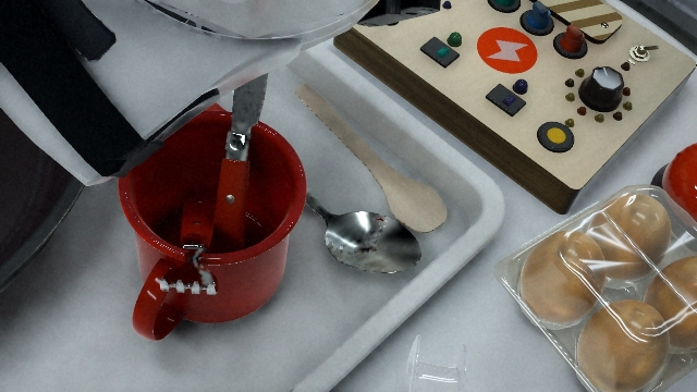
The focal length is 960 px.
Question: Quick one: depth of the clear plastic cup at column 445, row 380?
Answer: About 43.9cm from the camera.

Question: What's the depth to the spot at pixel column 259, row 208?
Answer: The camera is 54.9cm from the spot at pixel column 259, row 208.

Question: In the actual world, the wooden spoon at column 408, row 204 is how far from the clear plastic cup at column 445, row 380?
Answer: About 15.7cm, straight-line.

